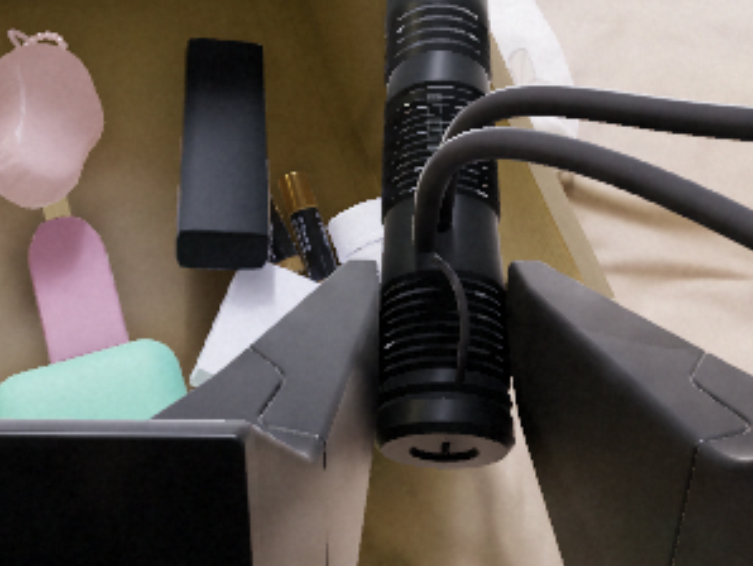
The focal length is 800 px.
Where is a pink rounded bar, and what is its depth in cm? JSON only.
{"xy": [89, 327], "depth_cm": 23.7}
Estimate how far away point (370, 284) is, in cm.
9.6
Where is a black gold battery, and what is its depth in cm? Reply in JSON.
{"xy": [317, 271], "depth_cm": 26.1}
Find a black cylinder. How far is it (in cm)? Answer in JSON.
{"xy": [445, 112], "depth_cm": 11.9}
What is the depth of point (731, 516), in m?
0.055
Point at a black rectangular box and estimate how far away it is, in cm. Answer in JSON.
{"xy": [228, 231], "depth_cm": 22.2}
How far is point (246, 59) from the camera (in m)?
0.268
